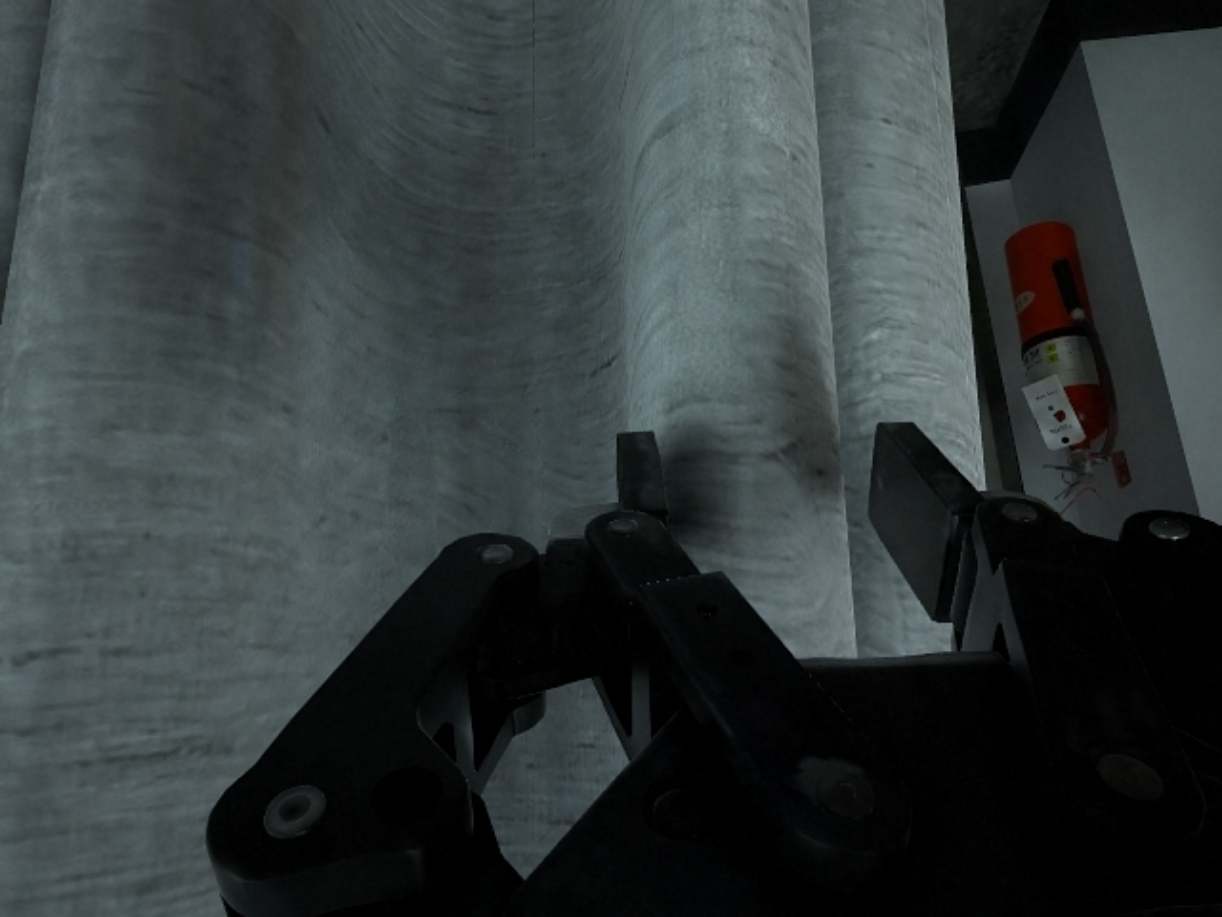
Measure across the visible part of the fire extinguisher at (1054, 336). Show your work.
True size ≈ 49.9 cm
Edges: (1027, 226), (1091, 481)
Size in the image = √((1091 - 1027)² + (481 - 226)²) = 263 px
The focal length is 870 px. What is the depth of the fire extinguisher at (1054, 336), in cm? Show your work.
Depth = focal length · true size / size in the image = 870 · 49.9 / 263 = 165.1 cm
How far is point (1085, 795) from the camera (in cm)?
7.4
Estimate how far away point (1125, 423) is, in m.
1.510
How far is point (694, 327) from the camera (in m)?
0.182
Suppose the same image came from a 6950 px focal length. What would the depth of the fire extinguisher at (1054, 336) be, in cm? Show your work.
Depth = focal length · true size / size in the image = 6950 · 49.9 / 263 = 1318.7 cm
